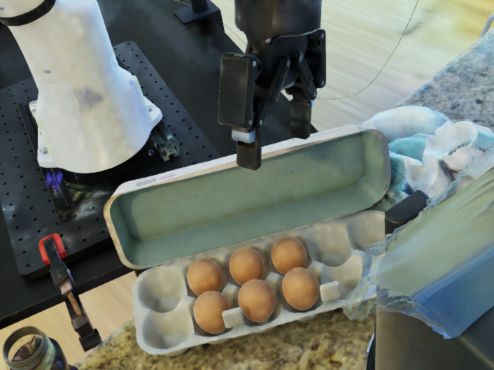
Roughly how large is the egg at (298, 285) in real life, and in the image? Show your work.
Actual size ≈ 4.0 cm
Edges: (286, 273), (315, 302)
Size in the image = √((315 − 286)² + (302 − 273)²) = 41 px
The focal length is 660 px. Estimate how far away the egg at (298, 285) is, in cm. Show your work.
Distance from the camera = focal length × actual size ÷ size in the image = 660 × 4.0 ÷ 41 = 64.4 cm
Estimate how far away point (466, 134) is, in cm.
71.1
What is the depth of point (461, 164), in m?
0.698
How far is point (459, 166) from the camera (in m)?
0.706
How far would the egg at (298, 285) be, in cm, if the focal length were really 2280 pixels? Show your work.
Distance from the camera = focal length × actual size ÷ size in the image = 2280 × 4.0 ÷ 41 = 222.4 cm
